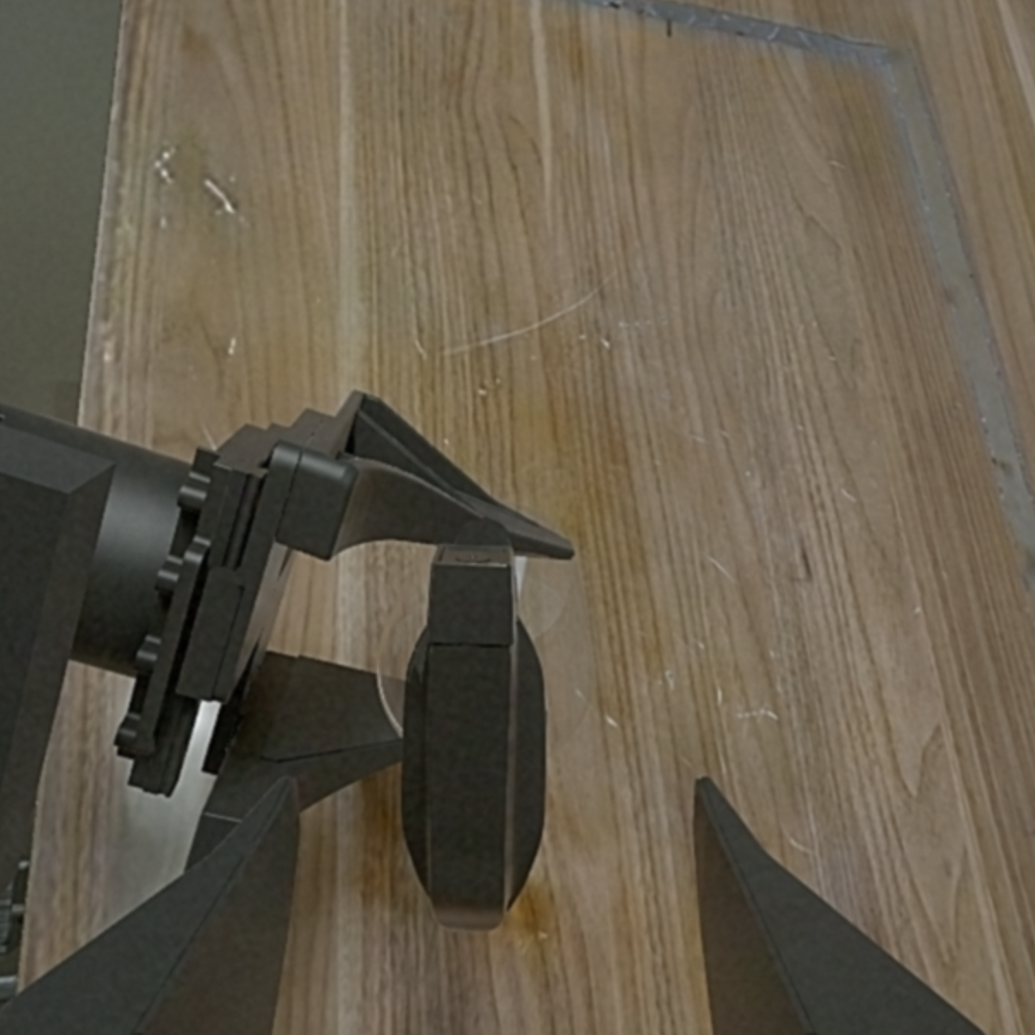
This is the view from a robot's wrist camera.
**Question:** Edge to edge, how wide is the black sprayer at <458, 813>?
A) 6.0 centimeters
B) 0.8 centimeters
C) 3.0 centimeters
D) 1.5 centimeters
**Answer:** C)

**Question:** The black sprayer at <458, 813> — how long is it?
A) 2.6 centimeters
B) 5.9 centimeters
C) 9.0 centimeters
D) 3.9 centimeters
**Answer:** C)

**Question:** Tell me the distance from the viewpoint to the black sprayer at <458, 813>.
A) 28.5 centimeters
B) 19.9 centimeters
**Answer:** B)

